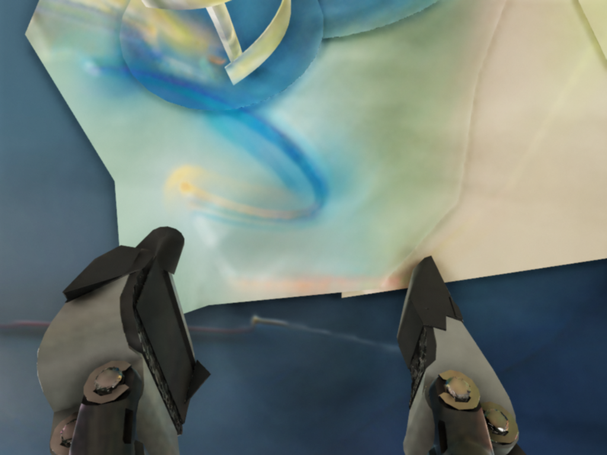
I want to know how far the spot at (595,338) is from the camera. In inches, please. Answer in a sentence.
The camera sees the spot at (595,338) at a depth of 5 inches.
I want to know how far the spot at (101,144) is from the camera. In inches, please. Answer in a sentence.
The camera sees the spot at (101,144) at a depth of 5 inches.
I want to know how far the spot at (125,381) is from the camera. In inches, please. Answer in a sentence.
The camera sees the spot at (125,381) at a depth of 3 inches.
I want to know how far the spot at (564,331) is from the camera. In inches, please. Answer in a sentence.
The camera sees the spot at (564,331) at a depth of 5 inches.
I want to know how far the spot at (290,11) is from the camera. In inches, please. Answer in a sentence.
The camera sees the spot at (290,11) at a depth of 4 inches.
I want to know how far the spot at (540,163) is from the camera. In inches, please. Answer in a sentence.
The camera sees the spot at (540,163) at a depth of 5 inches.
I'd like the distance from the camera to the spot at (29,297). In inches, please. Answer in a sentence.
In this image, the depth of the spot at (29,297) is roughly 6 inches.
